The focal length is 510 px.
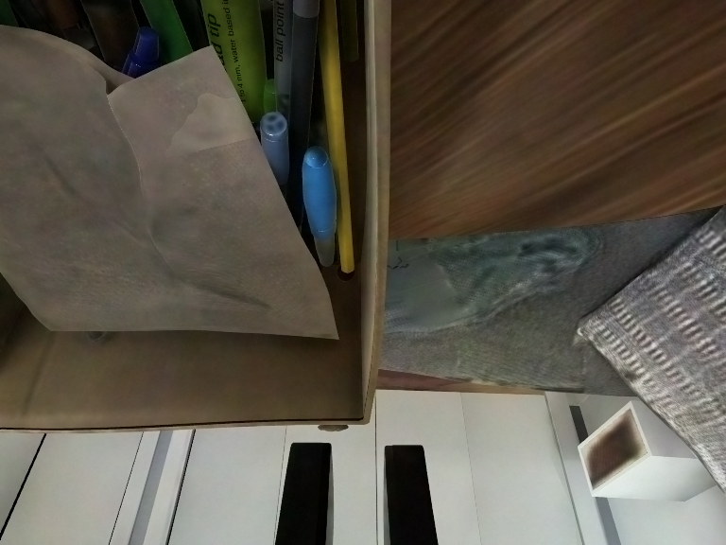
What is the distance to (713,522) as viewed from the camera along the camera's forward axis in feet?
4.83

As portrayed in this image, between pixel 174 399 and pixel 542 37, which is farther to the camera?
pixel 174 399

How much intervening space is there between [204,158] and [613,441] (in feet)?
5.31

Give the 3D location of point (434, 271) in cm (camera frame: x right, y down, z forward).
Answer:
(12.9, -0.3, 92.2)

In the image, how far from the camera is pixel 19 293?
22.8 cm

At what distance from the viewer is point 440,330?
3.694 feet

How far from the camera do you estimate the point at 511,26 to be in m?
0.20

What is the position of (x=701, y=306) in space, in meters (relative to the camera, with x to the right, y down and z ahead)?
(0.566, 0.056, 0.851)

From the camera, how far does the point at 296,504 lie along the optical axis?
0.254ft

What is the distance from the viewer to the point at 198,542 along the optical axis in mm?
1772

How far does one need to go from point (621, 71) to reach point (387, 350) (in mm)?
1029

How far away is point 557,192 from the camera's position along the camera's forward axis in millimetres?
264

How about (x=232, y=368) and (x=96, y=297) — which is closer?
(x=96, y=297)

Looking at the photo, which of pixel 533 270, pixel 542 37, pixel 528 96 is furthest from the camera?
pixel 533 270

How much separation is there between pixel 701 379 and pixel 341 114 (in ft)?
3.17

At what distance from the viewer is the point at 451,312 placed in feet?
3.35

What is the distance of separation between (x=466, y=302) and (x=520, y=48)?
2.669 ft
